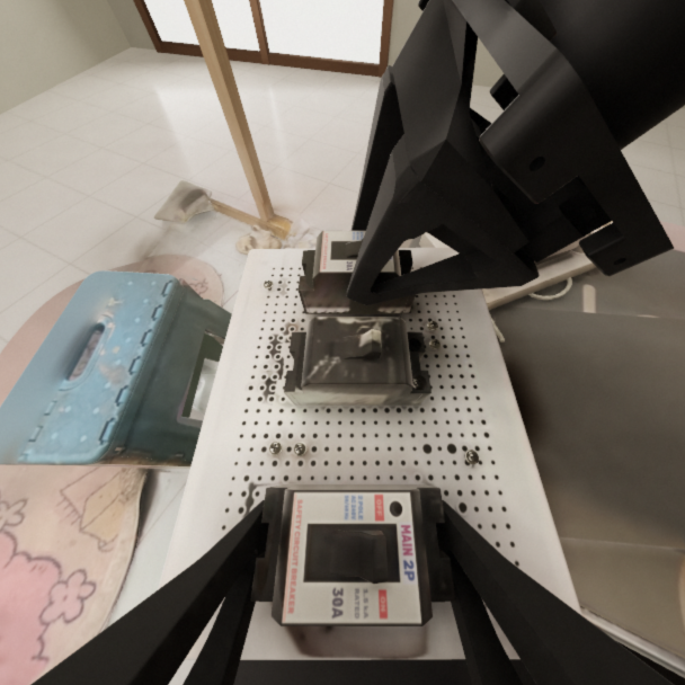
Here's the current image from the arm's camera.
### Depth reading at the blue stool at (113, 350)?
352 mm

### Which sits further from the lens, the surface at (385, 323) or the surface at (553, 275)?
the surface at (553, 275)

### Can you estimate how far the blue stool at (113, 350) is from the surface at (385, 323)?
398 mm

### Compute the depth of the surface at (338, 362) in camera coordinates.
103 mm

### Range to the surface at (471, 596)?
81 mm

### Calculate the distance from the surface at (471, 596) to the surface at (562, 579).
51 mm

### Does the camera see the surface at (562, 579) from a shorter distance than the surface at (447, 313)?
yes

